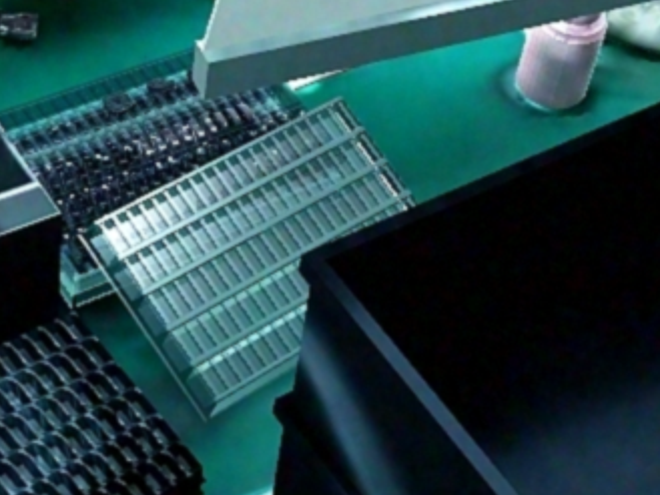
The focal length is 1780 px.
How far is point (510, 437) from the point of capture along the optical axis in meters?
1.371

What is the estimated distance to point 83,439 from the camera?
1378 mm

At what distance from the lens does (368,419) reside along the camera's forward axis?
4.147 ft

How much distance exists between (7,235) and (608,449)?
0.524 metres

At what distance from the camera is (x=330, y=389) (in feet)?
4.263

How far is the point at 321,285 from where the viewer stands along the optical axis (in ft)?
4.041

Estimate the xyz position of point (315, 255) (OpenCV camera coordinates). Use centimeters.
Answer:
(-1.0, 0.6, 124.2)

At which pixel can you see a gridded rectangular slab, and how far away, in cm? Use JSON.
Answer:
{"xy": [247, 307], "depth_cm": 158.6}

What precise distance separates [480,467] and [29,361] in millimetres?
441

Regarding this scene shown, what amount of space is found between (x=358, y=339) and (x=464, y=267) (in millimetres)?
183

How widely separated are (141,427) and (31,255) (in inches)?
8.65

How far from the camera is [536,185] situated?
1346 millimetres

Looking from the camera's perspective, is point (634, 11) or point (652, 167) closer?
point (652, 167)

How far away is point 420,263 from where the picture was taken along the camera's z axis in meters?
1.324

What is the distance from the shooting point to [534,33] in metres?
1.826

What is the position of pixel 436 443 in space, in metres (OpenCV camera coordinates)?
(0.071, 0.131, 1.189)
